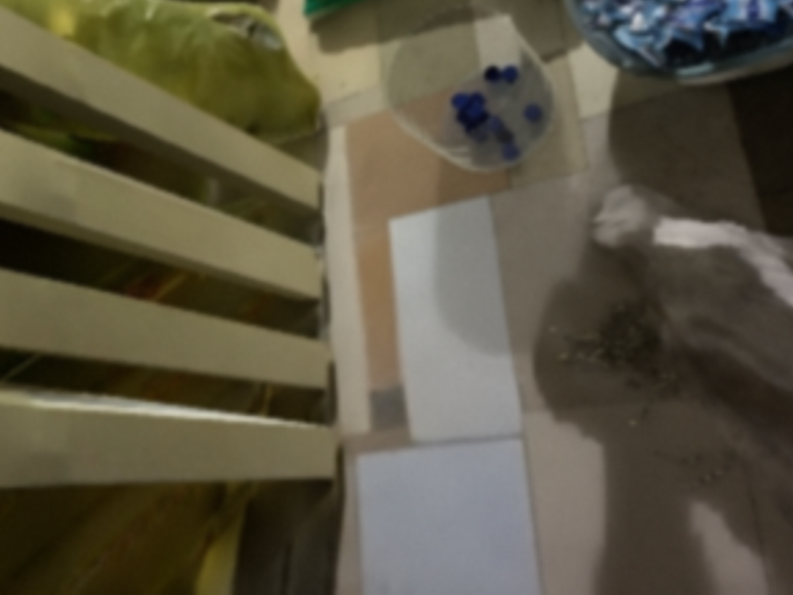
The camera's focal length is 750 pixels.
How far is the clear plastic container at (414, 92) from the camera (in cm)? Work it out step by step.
Physical span ≈ 28.0 cm
Edge pixels: (413, 33), (531, 151)
Span in pixels = √((531 - 413)² + (151 - 33)²) = 167 px
Depth = focal length · physical span / span in pixels = 750 · 28.0 / 167 = 125.7 cm
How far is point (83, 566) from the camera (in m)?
1.648
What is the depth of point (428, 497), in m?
1.228
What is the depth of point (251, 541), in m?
1.407
